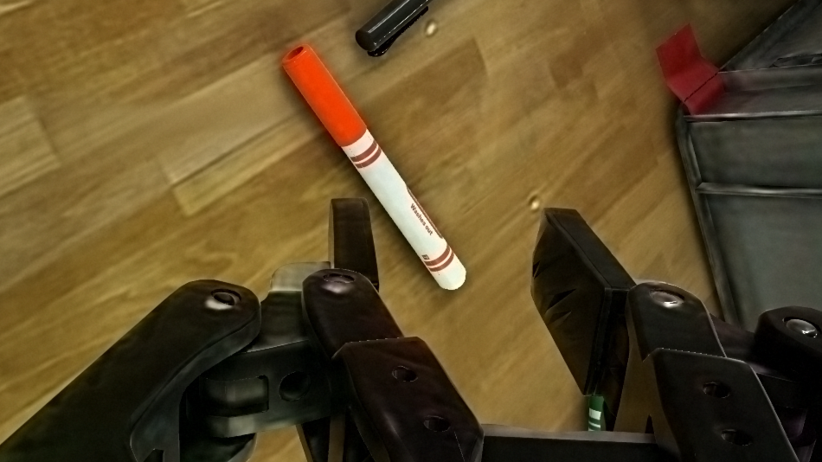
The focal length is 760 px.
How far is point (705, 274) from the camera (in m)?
0.499
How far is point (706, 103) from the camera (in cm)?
48.1
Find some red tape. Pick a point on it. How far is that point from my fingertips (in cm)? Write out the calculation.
Where the fingertips would meet: at (442, 238), depth ≈ 16.8 cm
Red tape: at (679, 62), depth ≈ 48.3 cm
Ahead = object depth - fingertip depth = 48.3 - 16.8 = 31.5 cm
Right of the fingertips ≈ 20.7 cm
Down from the fingertips ≈ -6.7 cm
Total distance = √(ahead² + right² + down²) = √(31.5² + 20.7² + (-6.7)²) = 38.3 cm
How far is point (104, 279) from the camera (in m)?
0.271
